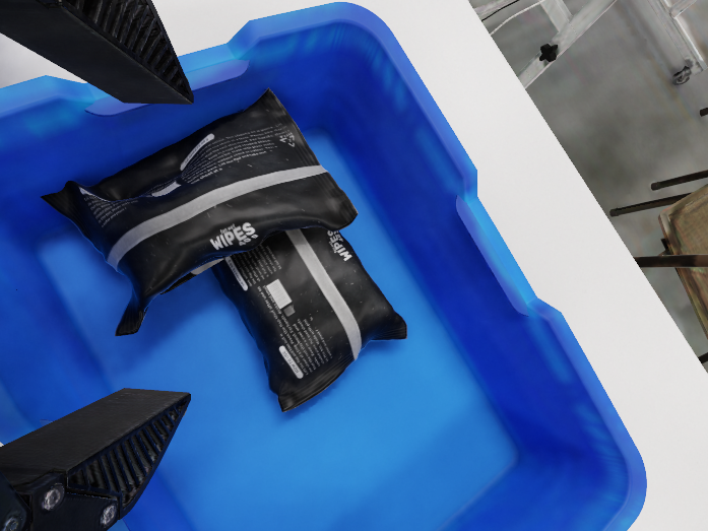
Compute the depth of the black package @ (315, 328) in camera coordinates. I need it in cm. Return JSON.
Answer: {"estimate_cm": 24.0}
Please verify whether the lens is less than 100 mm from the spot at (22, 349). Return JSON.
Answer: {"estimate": false}
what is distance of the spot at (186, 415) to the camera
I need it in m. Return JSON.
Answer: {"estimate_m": 0.242}
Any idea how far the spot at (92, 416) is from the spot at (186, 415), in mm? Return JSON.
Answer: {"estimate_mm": 109}
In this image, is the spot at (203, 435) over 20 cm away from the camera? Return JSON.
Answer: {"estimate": true}
